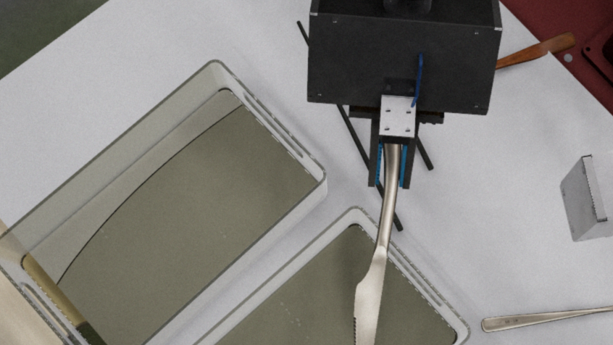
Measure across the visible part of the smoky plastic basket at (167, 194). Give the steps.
Actual span ≈ 16.4 cm
Opposite edges: (102, 150), (223, 290)
Span in the image = √((223 - 102)² + (290 - 150)²) = 185 px
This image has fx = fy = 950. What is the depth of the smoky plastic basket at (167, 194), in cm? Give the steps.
Depth = focal length · actual span / span in the image = 950 · 16.4 / 185 = 84.2 cm
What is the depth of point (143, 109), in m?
0.921
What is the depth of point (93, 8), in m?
1.597
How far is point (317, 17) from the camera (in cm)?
69.7
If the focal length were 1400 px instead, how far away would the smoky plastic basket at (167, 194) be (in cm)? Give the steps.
Depth = focal length · actual span / span in the image = 1400 · 16.4 / 185 = 124.1 cm
